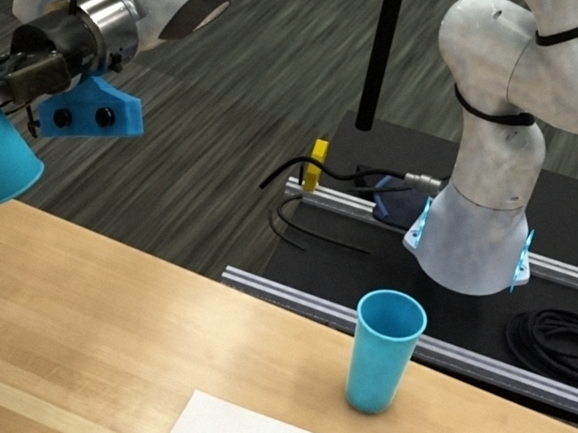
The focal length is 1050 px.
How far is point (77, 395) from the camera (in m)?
1.133
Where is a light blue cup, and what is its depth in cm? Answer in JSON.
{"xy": [377, 383], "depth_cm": 115.6}
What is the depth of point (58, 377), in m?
1.146
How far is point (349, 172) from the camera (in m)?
1.822
